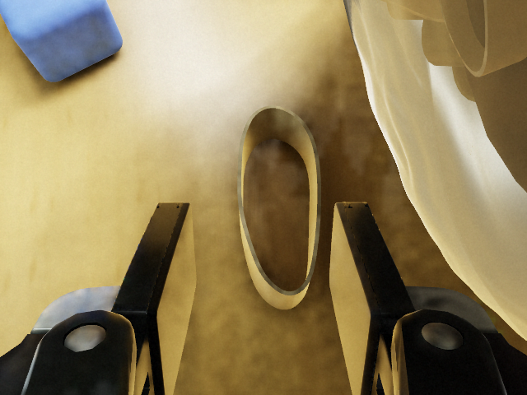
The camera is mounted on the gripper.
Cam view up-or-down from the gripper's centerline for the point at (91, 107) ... Up.
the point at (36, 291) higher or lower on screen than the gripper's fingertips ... Lower.
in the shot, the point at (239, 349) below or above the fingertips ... Below.
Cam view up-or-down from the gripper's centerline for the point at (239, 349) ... Down.
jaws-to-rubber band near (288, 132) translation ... 8 mm right / 10 mm up / 47 mm forward.
